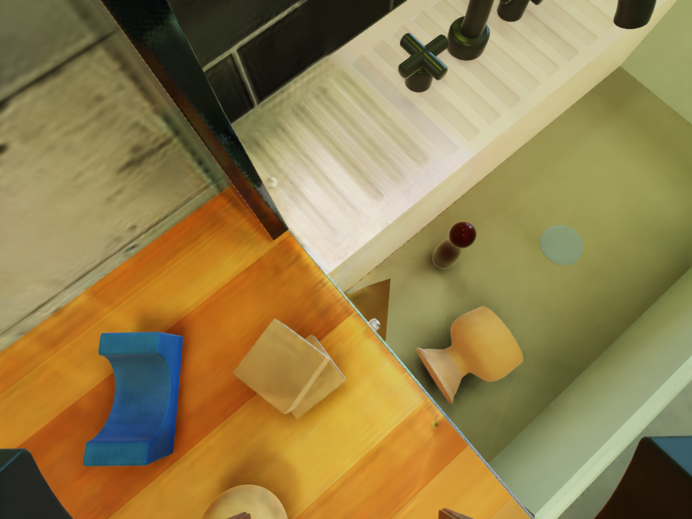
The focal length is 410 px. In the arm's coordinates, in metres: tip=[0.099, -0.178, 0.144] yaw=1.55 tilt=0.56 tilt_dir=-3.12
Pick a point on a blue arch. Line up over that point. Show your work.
Blue arch: at (159, 357)
Spot straight below the gripper: (348, 471)
Error right in the picture ~ -0.092 m
Error up in the picture ~ 0.059 m
Picture right, in the arm's axes = (cos(yaw), sin(yaw)) = (cos(1.55), sin(1.55)) = (0.021, 1.000)
Picture up, in the arm's axes = (-sin(yaw), cos(yaw)) = (-1.000, 0.021)
Move = error right * picture right + error up * picture up = -0.092 * (0.021, 1.000) + 0.059 * (-1.000, 0.021) = (-0.061, -0.091) m
New position = tip + move = (0.099, -0.178) + (-0.061, -0.091) = (0.038, -0.269) m
Distance to move = sqrt((-0.061)**2 + (-0.091)**2) = 0.110 m
Lined up before moving (within 0.02 m)? 0.110 >= 0.02, so no
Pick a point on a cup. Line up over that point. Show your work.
Cup: at (474, 335)
Spot straight below the gripper: (348, 471)
Error right in the picture ~ 0.084 m
Error up in the picture ~ 0.070 m
Picture right, in the arm's axes = (cos(yaw), sin(yaw)) = (cos(1.55), sin(1.55)) = (0.021, 1.000)
Picture up, in the arm's axes = (-sin(yaw), cos(yaw)) = (-1.000, 0.021)
Move = error right * picture right + error up * picture up = 0.084 * (0.021, 1.000) + 0.070 * (-1.000, 0.021) = (-0.068, 0.085) m
New position = tip + move = (0.099, -0.178) + (-0.068, 0.085) = (0.031, -0.093) m
Distance to move = sqrt((-0.068)**2 + 0.085**2) = 0.109 m
Lined up before moving (within 0.02 m)? 0.109 >= 0.02, so no
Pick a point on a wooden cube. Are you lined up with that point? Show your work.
Wooden cube: at (287, 378)
Spot straight below the gripper: (348, 471)
Error right in the picture ~ -0.025 m
Error up in the picture ~ 0.047 m
Picture right, in the arm's axes = (cos(yaw), sin(yaw)) = (cos(1.55), sin(1.55)) = (0.021, 1.000)
Picture up, in the arm's axes = (-sin(yaw), cos(yaw)) = (-1.000, 0.021)
Move = error right * picture right + error up * picture up = -0.025 * (0.021, 1.000) + 0.047 * (-1.000, 0.021) = (-0.048, -0.024) m
New position = tip + move = (0.099, -0.178) + (-0.048, -0.024) = (0.051, -0.202) m
Distance to move = sqrt((-0.048)**2 + (-0.024)**2) = 0.054 m
Lined up (within 0.02 m)? 0.054 >= 0.02, so no
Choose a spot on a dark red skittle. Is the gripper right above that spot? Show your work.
Dark red skittle: at (463, 234)
Spot straight below the gripper: (348, 471)
Error right in the picture ~ 0.075 m
Error up in the picture ~ 0.132 m
Picture right, in the arm's axes = (cos(yaw), sin(yaw)) = (cos(1.55), sin(1.55)) = (0.021, 1.000)
Picture up, in the arm's axes = (-sin(yaw), cos(yaw)) = (-1.000, 0.021)
Move = error right * picture right + error up * picture up = 0.075 * (0.021, 1.000) + 0.132 * (-1.000, 0.021) = (-0.130, 0.078) m
New position = tip + move = (0.099, -0.178) + (-0.130, 0.078) = (-0.031, -0.100) m
Distance to move = sqrt((-0.130)**2 + 0.078**2) = 0.152 m
Lined up (within 0.02 m)? 0.152 >= 0.02, so no
